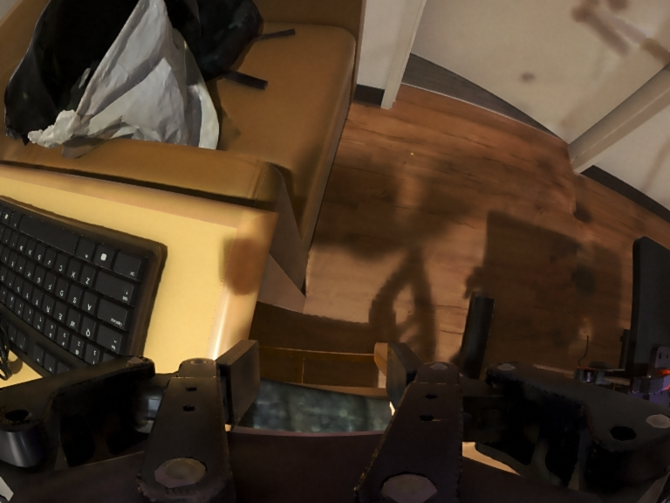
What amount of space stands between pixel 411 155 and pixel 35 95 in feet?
3.642

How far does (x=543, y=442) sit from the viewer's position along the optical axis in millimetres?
50

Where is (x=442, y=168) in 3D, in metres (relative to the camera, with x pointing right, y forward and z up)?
(0.403, 1.083, 0.308)

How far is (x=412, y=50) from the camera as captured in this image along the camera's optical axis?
116.9cm

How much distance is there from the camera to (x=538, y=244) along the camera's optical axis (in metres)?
1.034

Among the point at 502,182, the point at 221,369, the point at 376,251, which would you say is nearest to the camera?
the point at 221,369

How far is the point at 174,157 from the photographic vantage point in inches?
12.47

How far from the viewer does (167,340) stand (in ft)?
0.666

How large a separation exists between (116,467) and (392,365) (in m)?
0.099

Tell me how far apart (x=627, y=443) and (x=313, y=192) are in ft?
2.143

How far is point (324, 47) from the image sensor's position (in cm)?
63.0

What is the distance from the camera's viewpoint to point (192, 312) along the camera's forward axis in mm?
208

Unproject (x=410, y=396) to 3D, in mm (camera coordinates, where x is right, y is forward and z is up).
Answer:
(14, 52, -27)

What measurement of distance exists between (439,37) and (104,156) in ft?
4.223

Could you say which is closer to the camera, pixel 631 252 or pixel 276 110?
pixel 276 110

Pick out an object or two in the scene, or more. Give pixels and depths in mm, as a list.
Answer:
- white plastic bag (132,95): 317 mm

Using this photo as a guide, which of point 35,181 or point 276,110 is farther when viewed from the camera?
point 276,110

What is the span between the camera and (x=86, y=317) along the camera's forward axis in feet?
0.595
